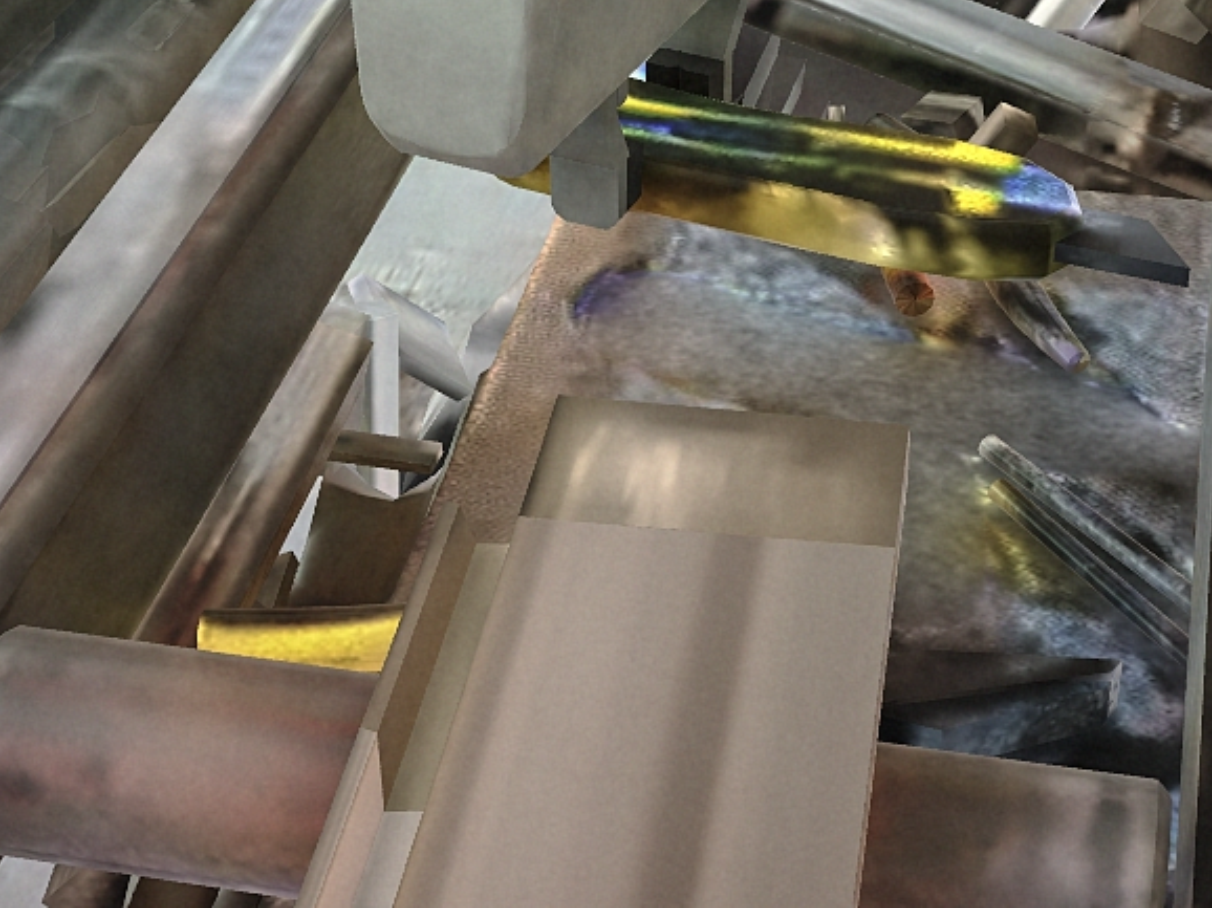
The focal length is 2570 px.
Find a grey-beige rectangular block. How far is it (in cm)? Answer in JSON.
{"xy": [755, 466], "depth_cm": 40.1}
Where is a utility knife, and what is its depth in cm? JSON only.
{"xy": [1001, 233], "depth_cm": 58.9}
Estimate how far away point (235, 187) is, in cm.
55.0
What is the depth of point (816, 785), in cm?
34.1
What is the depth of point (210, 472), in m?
0.532
